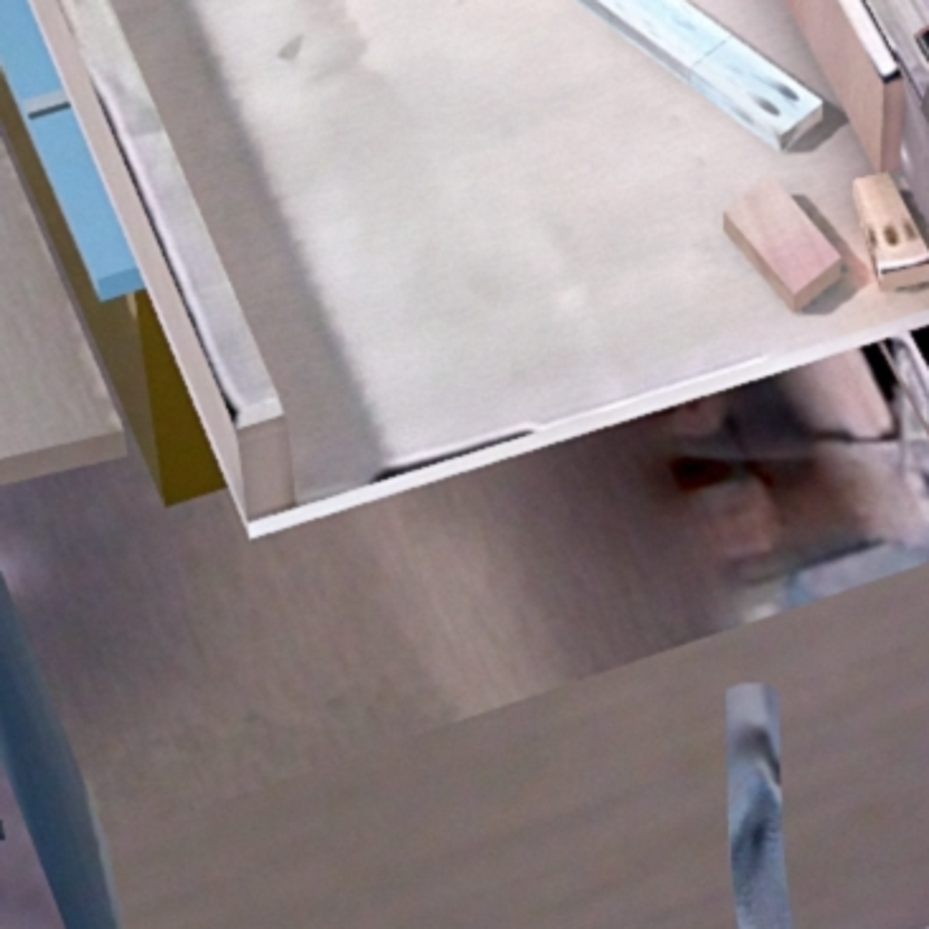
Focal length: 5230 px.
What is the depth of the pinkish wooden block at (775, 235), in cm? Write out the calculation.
True size ~ 8.9 cm
Opposite edges: (743, 197), (822, 291)
Size in pixels = sqrt((822 - 743)**2 + (291 - 197)**2) = 123 px
Distance from the camera = focal length * true size / size in pixels = 5230 * 8.9 / 123 = 378.4 cm
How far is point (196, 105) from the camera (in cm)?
370.8
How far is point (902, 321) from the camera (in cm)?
360.2
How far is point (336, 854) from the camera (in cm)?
387.9
